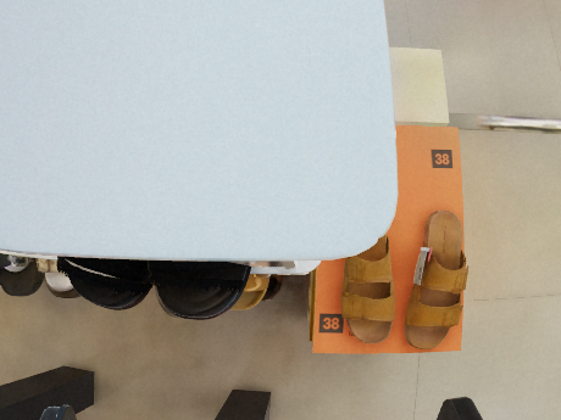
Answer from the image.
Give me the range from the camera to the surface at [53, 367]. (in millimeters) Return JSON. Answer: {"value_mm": 1290}
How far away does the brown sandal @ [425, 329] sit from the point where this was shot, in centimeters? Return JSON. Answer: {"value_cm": 74.6}
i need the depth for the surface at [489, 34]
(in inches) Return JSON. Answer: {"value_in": 54.8}
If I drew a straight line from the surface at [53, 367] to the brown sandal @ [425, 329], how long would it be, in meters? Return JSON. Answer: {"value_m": 1.184}
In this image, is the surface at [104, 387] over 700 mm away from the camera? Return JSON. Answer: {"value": true}
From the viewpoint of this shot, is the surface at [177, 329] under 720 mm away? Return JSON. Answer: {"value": false}
